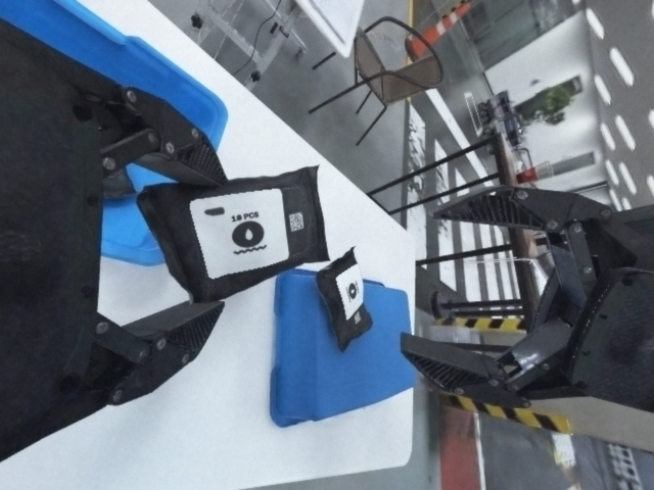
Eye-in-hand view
Q: Distance of the chair seen at 371,72 from the lens? Tell me briefly.
A: I'd estimate 1700 mm.
Q: Pixel 101,380 further away than the table seen at 199,17? True or false?
A: false
Q: Is the high desk seen at 508,167 nearer than 790 mm to the camera or not? True or false?
A: false
Q: From where the camera is, is the black packet seen at 241,213 the more distant one compared to pixel 204,449? True or false?
A: false
Q: Please identify which of pixel 175,439 and pixel 544,239 is nearest the camera. Tell me briefly.
A: Pixel 175,439 is closest.
